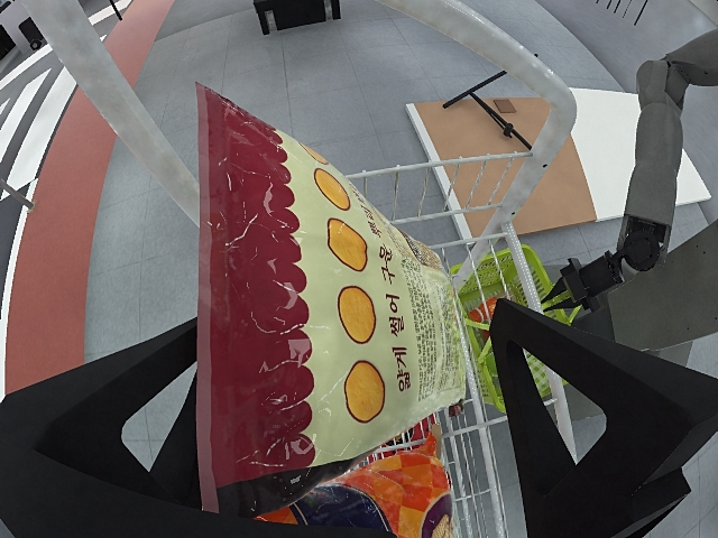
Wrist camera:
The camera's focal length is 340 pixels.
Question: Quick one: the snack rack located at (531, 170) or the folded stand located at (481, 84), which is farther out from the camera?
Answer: The folded stand is further.

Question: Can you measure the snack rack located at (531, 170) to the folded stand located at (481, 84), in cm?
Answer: The distance is about 160.8 centimetres.

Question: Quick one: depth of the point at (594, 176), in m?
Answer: Depth: 1.362 metres.

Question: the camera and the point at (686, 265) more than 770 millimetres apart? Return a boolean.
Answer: False

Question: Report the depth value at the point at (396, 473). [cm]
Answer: About 18.7 centimetres from the camera.

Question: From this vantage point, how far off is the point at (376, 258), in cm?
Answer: Depth: 13.6 centimetres.

